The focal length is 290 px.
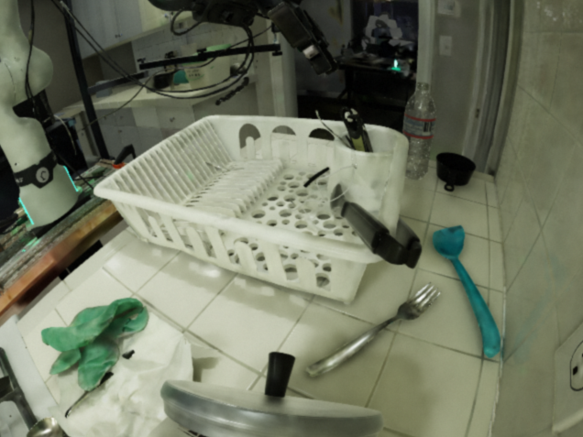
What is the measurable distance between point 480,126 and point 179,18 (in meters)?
1.869

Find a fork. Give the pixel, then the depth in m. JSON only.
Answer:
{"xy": [313, 369], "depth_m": 0.268}

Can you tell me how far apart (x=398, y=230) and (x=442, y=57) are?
142.0 centimetres

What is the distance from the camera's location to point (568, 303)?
0.149 metres

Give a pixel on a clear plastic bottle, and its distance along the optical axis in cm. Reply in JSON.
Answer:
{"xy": [416, 109], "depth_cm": 47.0}

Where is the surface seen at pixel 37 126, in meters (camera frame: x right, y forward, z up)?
(-0.555, 0.442, 0.200)

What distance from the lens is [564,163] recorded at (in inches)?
8.08

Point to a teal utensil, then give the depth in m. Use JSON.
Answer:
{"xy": [454, 246], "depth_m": 0.393}

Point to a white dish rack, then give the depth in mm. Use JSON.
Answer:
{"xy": [179, 171], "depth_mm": 532}

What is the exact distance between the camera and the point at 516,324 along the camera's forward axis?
0.242 meters

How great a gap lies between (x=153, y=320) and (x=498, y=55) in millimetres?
1558

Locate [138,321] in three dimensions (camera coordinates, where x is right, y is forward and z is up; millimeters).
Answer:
(-194, 320, -131)

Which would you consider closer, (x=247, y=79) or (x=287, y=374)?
(x=287, y=374)

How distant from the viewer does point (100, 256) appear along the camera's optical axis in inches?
16.88

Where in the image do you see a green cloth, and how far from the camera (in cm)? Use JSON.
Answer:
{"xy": [96, 342], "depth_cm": 28.4}

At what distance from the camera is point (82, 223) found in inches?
22.97

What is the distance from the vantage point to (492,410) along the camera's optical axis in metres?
0.200

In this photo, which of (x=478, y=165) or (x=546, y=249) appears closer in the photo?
(x=546, y=249)

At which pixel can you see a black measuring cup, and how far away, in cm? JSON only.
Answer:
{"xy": [459, 165], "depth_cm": 57.3}

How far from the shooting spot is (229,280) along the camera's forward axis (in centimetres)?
38.1

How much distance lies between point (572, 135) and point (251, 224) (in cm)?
35.0

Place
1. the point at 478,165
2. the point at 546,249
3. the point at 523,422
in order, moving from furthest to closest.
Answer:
the point at 478,165
the point at 546,249
the point at 523,422

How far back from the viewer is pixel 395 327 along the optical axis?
11.94 inches
